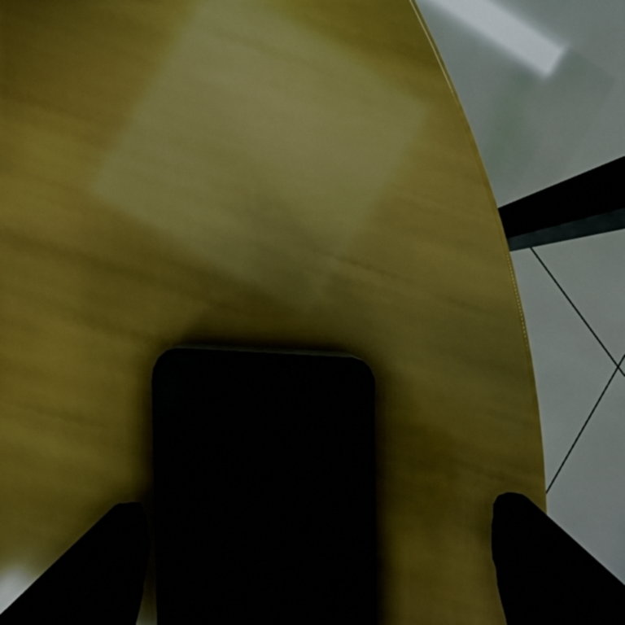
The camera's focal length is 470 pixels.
Point (119, 72) has a depth from the camera of eleven centimetres.
Horizontally, point (119, 32) is offset from the gripper to the left.
In my own camera frame, to point at point (151, 30) I have to go up.
Horizontally, point (119, 72) is offset from the gripper to the left.
To center on point (151, 30), the arm must translate left.
The axial distance from the jaws to point (151, 30) is six centimetres.
Projected onto the approach axis, the distance from the fingertips to point (119, 32) comes to six centimetres.
